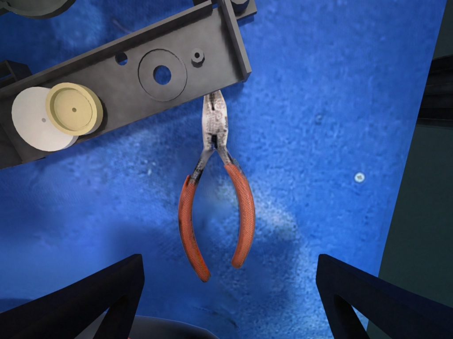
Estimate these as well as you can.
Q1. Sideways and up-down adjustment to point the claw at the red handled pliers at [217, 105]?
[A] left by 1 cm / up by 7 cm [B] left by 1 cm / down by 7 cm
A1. A

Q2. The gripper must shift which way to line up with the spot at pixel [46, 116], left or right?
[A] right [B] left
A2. B

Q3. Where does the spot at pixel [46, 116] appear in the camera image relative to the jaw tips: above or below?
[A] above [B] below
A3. A

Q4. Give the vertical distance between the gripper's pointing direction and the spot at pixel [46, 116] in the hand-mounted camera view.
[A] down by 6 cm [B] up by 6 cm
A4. B

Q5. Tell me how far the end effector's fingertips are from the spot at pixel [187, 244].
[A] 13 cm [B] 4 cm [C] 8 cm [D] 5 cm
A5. D

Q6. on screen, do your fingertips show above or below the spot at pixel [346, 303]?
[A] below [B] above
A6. B

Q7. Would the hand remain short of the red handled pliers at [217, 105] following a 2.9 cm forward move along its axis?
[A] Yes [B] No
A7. A

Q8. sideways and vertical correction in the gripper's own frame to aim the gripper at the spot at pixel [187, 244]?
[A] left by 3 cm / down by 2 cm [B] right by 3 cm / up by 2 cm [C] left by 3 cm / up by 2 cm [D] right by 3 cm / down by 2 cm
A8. A

